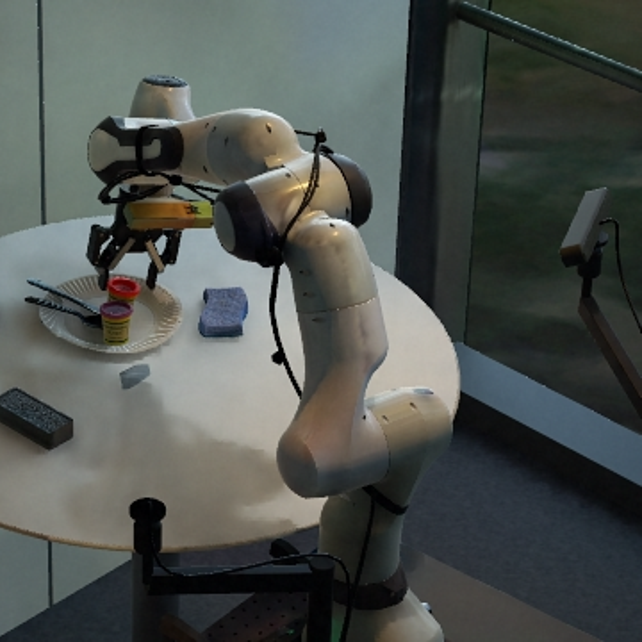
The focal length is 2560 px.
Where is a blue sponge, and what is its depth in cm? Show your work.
Position in the image: (230, 316)
Endpoints: (203, 312), (247, 312)
Size in the image = 247 - 203 = 44 px
Actual size ≈ 7.0 cm
Depth = focal length * actual size / size in the image = 2560 * 7.0 / 44 = 407.3 cm
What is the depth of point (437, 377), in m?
3.841
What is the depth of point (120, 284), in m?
3.980
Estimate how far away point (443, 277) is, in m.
5.629
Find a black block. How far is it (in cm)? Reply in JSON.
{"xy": [16, 407], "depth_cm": 374.1}
